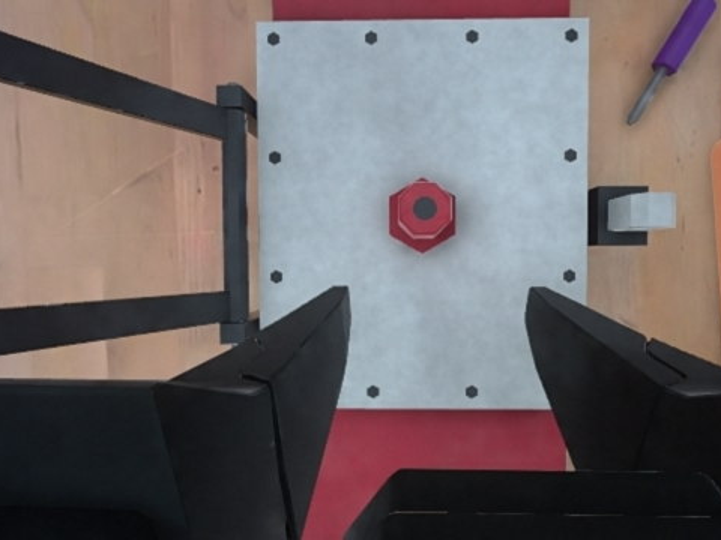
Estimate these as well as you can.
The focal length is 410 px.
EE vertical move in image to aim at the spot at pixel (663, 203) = Up
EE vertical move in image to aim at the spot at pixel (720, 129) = Up
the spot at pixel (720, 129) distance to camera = 25 cm
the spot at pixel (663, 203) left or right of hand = Right
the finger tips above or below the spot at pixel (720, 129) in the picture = Below
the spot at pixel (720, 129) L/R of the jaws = Right
